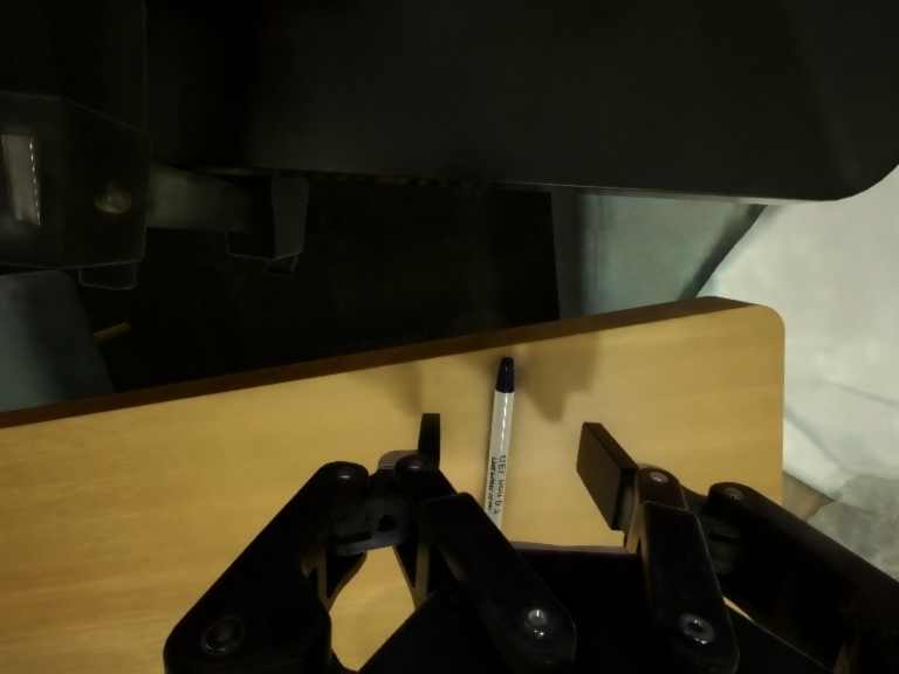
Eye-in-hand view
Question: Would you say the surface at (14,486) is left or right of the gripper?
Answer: Left for the surface at (14,486).

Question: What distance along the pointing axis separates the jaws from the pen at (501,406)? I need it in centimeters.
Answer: About 1 centimeter, forward only.

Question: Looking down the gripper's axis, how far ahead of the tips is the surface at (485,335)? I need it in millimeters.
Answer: 45 millimeters forward.

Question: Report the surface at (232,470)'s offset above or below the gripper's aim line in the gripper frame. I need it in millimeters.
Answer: It's 26 millimeters down.

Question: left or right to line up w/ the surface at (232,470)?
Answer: Easy: left.

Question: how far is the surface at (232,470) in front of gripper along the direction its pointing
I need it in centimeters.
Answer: 2 centimeters in the pointing direction.

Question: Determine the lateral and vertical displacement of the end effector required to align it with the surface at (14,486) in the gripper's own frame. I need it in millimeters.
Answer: You'd move 224 millimeters left and 33 millimeters down.

